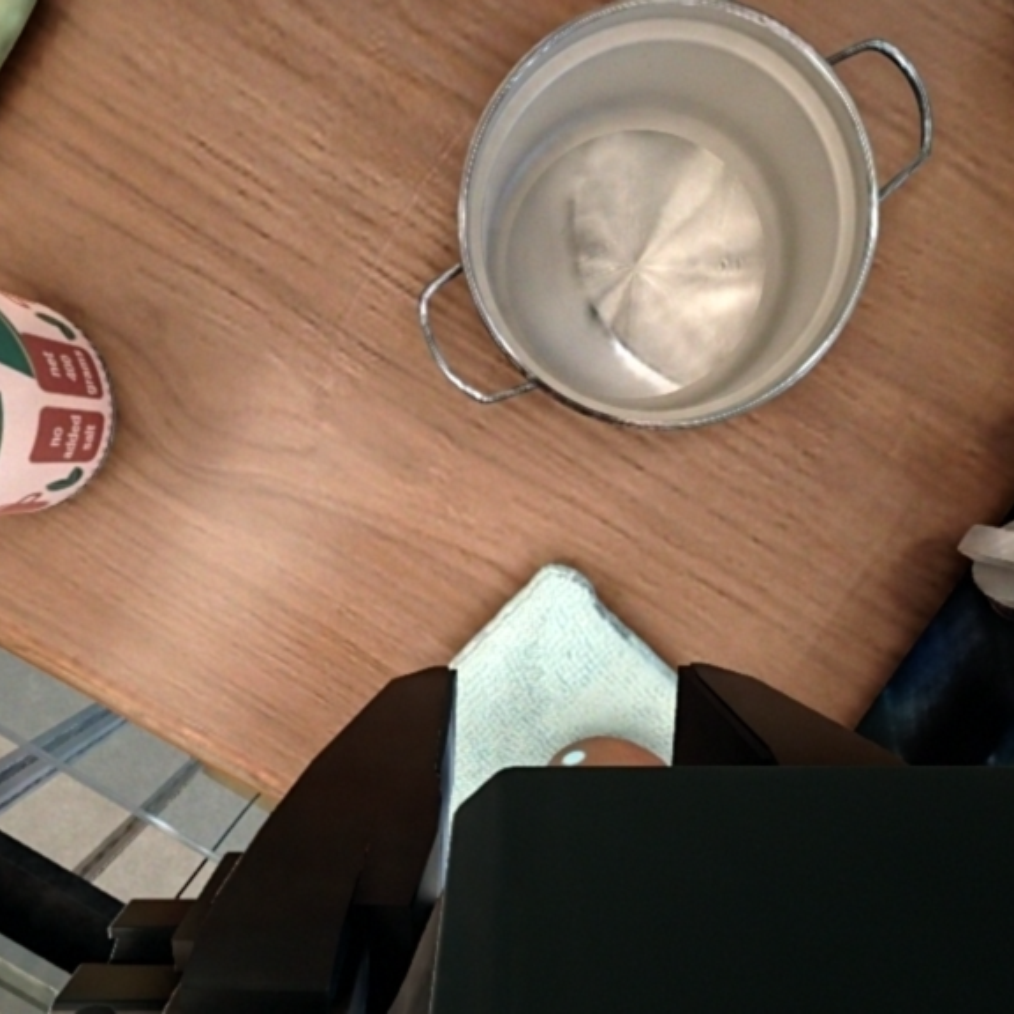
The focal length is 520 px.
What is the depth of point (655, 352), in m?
0.16
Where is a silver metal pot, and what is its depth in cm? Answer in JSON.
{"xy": [599, 227], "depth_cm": 15.4}
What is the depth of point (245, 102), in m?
0.15
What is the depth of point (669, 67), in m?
0.14
